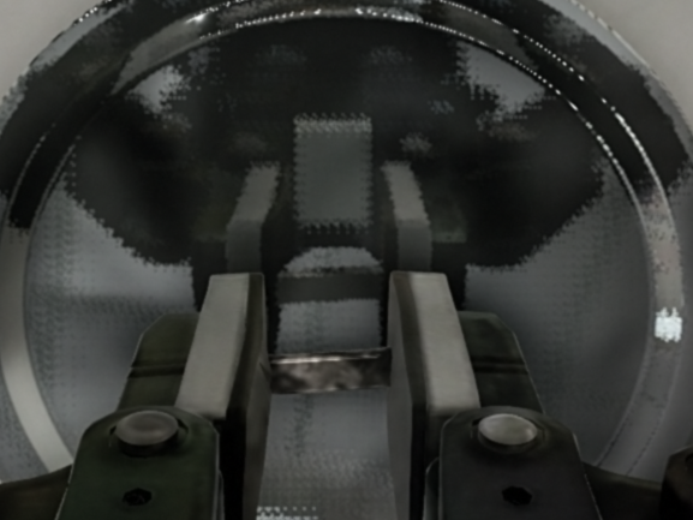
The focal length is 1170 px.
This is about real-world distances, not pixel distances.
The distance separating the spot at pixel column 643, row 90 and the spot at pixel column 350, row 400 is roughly 2.2 inches.
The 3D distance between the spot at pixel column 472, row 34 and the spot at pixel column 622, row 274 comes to 1.5 inches.
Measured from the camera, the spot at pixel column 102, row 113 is 5.6 inches away.
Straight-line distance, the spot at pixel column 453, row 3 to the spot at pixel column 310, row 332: 1.8 inches.
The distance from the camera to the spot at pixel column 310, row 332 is 6.0 inches.
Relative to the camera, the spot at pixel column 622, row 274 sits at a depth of 6.0 inches.
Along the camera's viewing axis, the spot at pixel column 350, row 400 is 6.2 inches out.
